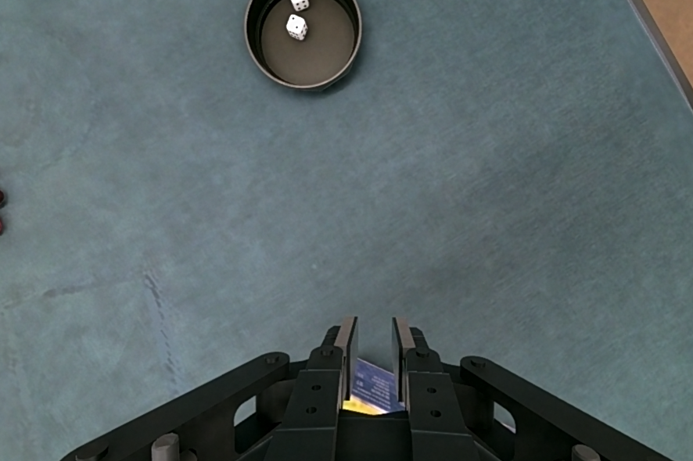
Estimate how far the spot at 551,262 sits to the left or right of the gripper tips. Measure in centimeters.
right by 13.7 centimeters
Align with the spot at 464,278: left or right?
right
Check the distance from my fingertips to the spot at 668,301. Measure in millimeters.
about 247 millimeters
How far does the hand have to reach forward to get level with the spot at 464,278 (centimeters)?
about 9.1 centimeters
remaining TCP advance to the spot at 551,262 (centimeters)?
about 9.1 centimeters
